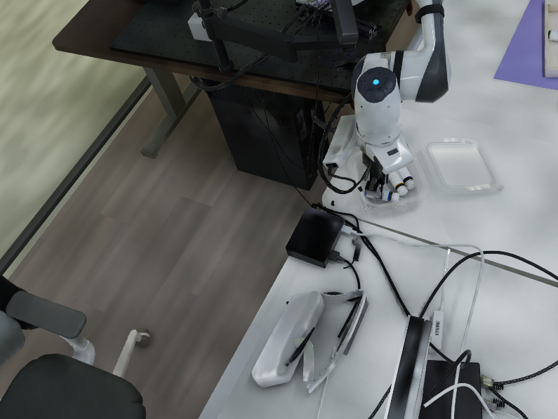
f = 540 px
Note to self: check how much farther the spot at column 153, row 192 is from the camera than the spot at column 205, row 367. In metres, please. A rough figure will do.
0.5 metres

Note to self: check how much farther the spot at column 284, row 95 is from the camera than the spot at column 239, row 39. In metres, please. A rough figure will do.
0.5 metres

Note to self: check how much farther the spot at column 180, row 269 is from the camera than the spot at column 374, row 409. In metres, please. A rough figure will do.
1.1 metres

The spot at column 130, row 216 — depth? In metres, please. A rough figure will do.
2.4 metres

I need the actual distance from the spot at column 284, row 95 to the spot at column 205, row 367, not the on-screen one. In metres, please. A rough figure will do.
1.0 metres

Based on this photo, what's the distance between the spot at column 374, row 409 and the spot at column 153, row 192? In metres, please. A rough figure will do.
1.6 metres

